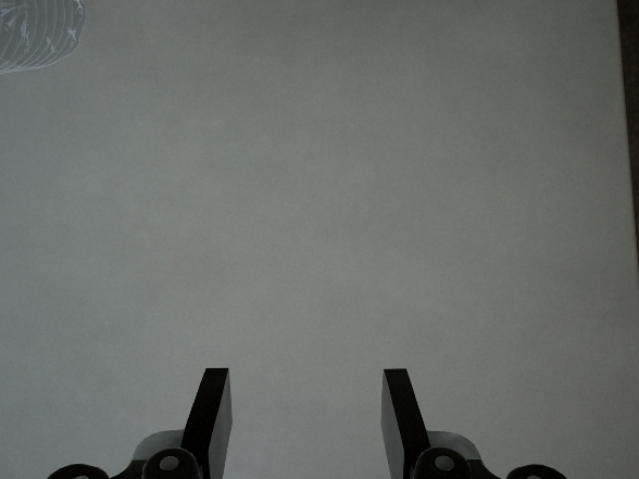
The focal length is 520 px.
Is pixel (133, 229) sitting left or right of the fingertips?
Left

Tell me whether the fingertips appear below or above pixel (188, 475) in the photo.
Above

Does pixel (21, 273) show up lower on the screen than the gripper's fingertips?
No

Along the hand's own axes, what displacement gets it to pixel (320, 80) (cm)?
0.8 cm right, then 8.6 cm up, then 16.7 cm forward

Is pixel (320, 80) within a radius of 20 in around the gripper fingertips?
Yes

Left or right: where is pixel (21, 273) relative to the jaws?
Left

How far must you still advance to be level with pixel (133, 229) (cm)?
About 17.1 cm

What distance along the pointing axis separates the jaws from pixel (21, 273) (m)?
About 0.173 m

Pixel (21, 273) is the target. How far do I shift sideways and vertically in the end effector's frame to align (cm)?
18.4 cm left, then 3.3 cm down

